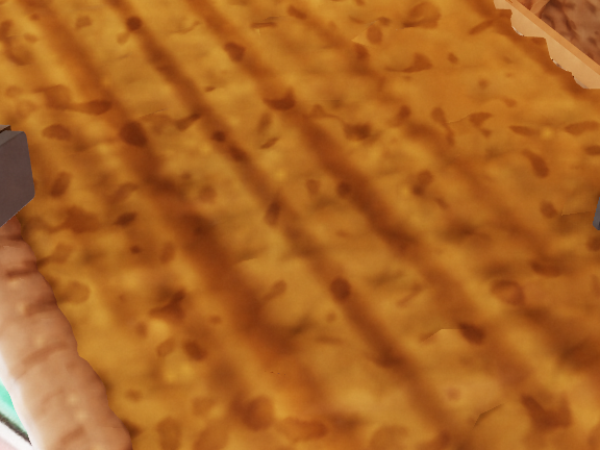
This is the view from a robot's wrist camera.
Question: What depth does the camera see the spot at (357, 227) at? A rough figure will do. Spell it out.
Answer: ten centimetres

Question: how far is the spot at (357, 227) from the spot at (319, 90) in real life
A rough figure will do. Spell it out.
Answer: three centimetres

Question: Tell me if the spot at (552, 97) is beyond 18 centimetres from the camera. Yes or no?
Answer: no

